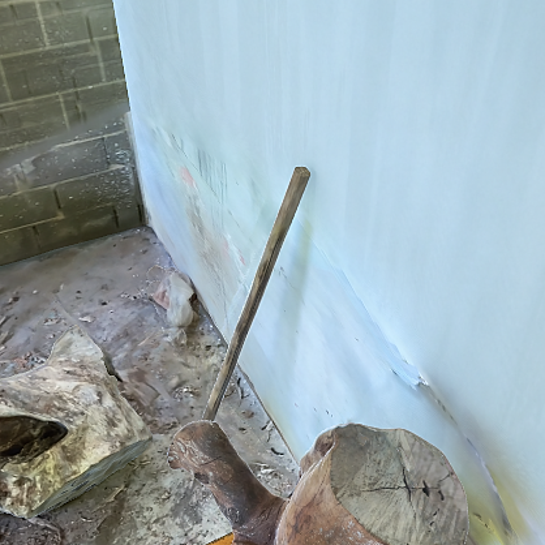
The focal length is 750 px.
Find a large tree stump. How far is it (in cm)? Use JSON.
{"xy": [327, 530], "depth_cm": 144.2}
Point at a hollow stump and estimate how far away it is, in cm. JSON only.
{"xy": [46, 429], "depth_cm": 255.1}
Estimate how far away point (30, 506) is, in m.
2.525
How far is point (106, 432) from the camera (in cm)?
258.9
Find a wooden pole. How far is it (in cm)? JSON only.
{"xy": [287, 213], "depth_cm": 195.8}
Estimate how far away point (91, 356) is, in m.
2.752
